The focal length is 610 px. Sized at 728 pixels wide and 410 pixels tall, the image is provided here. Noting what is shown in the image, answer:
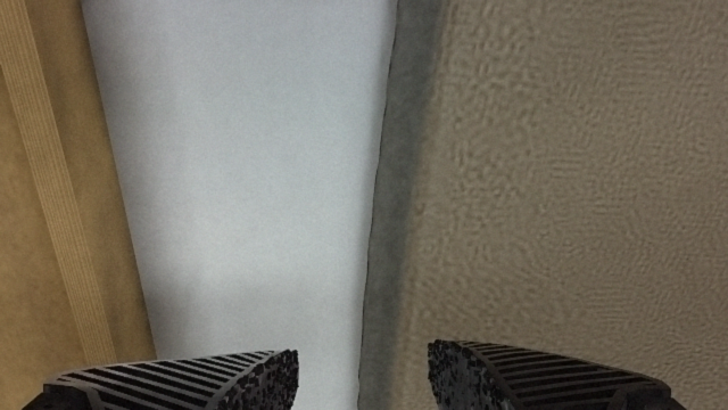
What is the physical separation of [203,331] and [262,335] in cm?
1.8

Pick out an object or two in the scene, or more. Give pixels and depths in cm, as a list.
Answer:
- wooden tray wall (116, 327): 16.2 cm

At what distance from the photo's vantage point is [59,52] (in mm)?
131

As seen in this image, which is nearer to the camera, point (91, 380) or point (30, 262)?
point (91, 380)

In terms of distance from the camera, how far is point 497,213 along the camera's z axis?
165 mm

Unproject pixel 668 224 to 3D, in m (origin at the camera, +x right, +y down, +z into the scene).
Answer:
(0.084, 0.006, 0.168)

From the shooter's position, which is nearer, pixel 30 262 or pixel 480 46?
pixel 480 46

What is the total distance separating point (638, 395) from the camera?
0.281 feet

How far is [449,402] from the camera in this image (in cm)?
11.5

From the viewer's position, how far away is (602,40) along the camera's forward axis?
14.3cm

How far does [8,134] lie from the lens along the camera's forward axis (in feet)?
0.487

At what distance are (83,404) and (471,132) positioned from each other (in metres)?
0.107

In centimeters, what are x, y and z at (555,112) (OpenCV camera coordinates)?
(4.8, -2.3, 15.2)

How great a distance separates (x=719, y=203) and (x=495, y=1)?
0.279 feet

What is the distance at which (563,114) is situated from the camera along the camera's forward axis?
0.152m

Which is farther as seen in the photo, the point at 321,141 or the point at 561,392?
the point at 321,141

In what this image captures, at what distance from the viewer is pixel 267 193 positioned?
0.166m

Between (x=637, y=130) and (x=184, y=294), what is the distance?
0.442 ft
